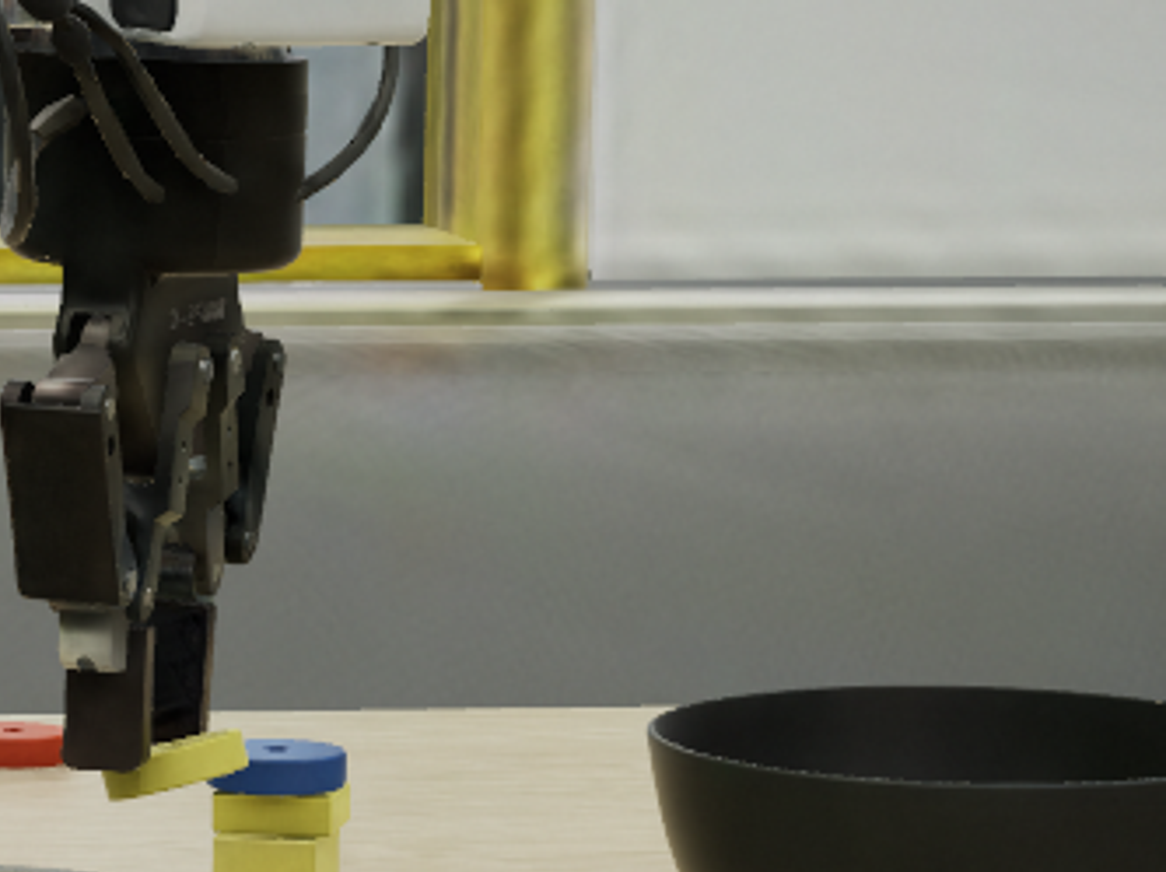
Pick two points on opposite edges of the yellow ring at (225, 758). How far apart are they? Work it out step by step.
True span ≈ 3.6 cm
Edge pixels: (105, 782), (245, 747)
Apparent span = √((245 - 105)² + (782 - 747)²) = 144 px
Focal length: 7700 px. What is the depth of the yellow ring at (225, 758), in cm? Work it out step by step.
Depth = focal length · true span / apparent span = 7700 · 3.6 / 144 = 192.5 cm
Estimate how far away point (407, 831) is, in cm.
229.6
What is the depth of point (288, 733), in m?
2.48
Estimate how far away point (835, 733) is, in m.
2.13
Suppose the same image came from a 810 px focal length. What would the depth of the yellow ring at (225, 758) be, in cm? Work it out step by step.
Depth = focal length · true span / apparent span = 810 · 3.6 / 144 = 20.2 cm
